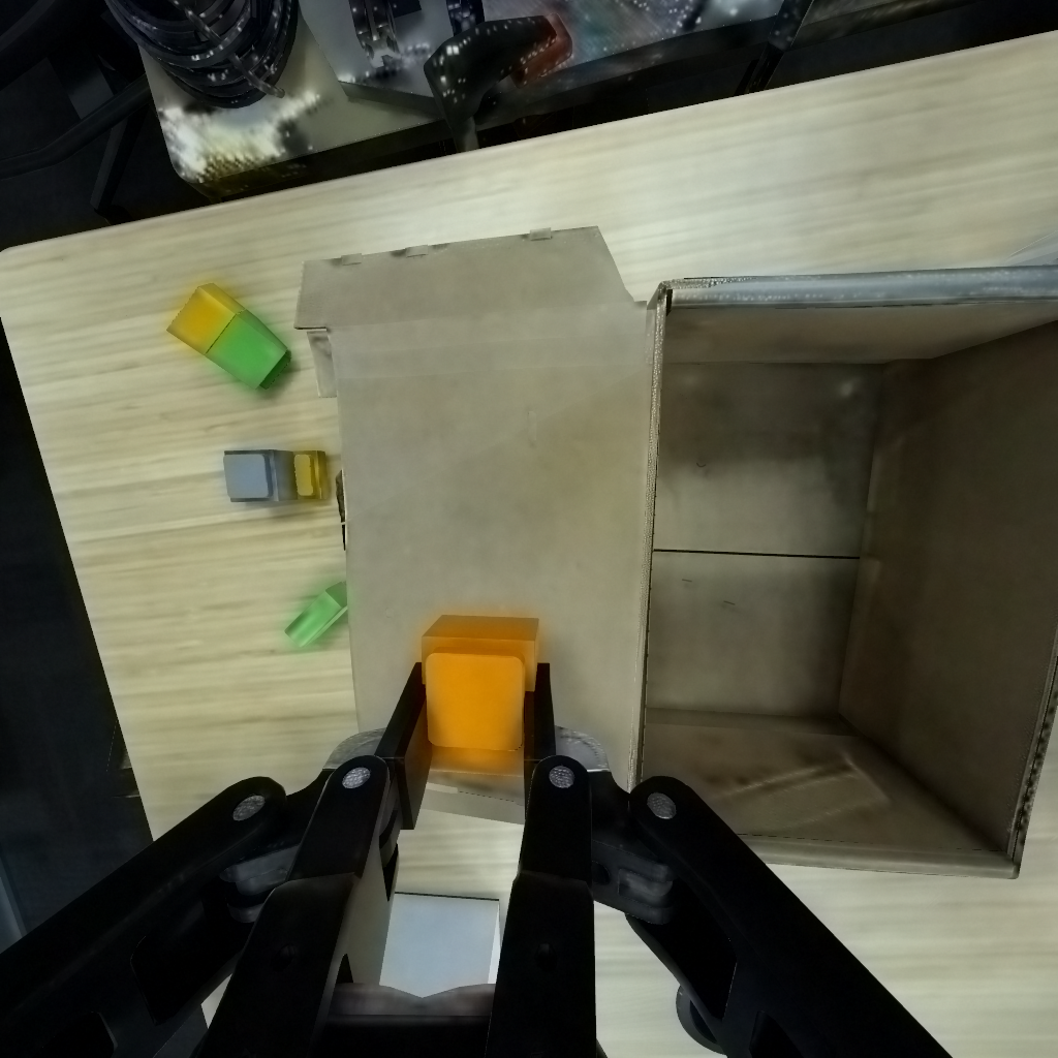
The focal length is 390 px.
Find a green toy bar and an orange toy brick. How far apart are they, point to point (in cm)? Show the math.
Green toy bar: at (332, 603), depth: about 25.8 cm
Orange toy brick: at (468, 679), depth: about 10.4 cm
Difference in the image plane: about 11.4 cm
Depth difference = 25.8 - 10.4 = 15.4 cm
Distance = sqrt(difference in the image plane^2 + depth difference^2) = sqrt(11.4^2 + 15.4^2) = 19.2 cm
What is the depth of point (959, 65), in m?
0.211
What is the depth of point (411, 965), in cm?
26.6
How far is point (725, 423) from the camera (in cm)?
24.2
